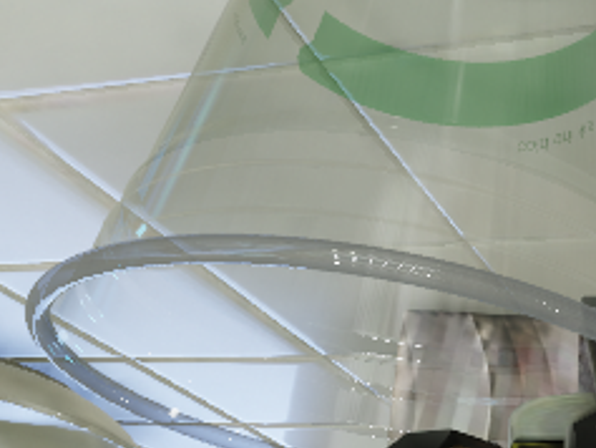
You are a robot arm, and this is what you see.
Q: Figure out the depth difference between point <144, 28> and the closer clear cup at <388, 144>
A: About 163 millimetres.
Q: What's the depth to point <33, 69>?
A: About 320 millimetres.
Q: Estimate how far point <69, 187> lies from the clear cup at <388, 144> in the physical scene.
A: About 279 millimetres.
Q: If you measured straight from point <33, 69> to point <3, 207> with a ruler, what would you get?
A: About 110 millimetres.
Q: Does point <3, 207> or point <94, 81> sit farther from the camera?
A: Point <3, 207>.
Q: Can you tell how far point <69, 187> is from the camera?
A: About 391 millimetres.
